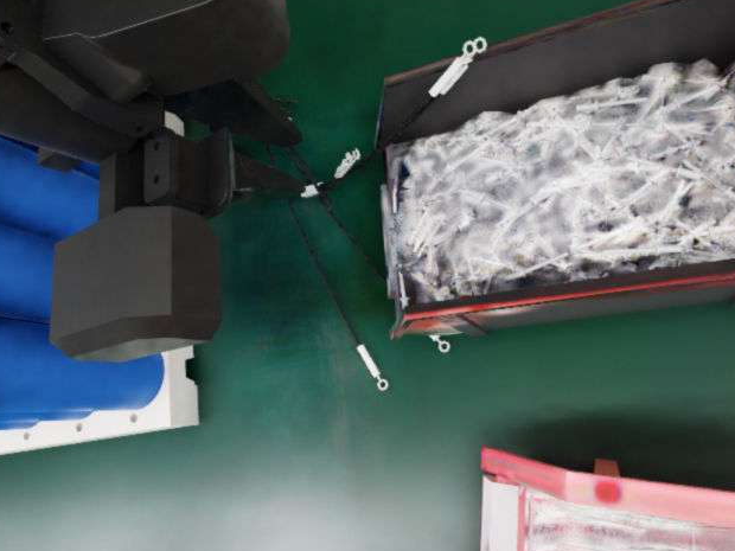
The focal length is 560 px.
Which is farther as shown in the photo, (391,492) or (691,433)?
(391,492)

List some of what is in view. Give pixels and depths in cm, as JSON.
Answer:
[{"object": "red bin", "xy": [646, 493], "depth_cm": 17.1}]

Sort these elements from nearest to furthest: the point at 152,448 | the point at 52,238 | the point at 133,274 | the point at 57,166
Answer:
the point at 133,274 < the point at 57,166 < the point at 52,238 < the point at 152,448

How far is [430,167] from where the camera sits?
0.263m

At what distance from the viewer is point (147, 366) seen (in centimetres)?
29.8

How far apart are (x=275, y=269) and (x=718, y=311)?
0.219m

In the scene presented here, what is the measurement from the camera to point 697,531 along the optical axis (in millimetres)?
219

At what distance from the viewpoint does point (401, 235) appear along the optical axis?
0.255m

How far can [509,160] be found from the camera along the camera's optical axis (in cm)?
24.5

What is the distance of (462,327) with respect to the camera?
24.2 cm

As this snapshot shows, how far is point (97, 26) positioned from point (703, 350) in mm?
247

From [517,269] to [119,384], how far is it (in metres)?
0.200

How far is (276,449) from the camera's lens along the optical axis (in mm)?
300

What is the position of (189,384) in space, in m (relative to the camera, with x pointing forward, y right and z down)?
(0.321, -0.102, 0.062)

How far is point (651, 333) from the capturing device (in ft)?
0.801

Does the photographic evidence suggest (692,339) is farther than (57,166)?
Yes

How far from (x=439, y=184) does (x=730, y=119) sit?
115mm

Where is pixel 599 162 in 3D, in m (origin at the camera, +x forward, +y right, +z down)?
(0.226, 0.093, -0.045)
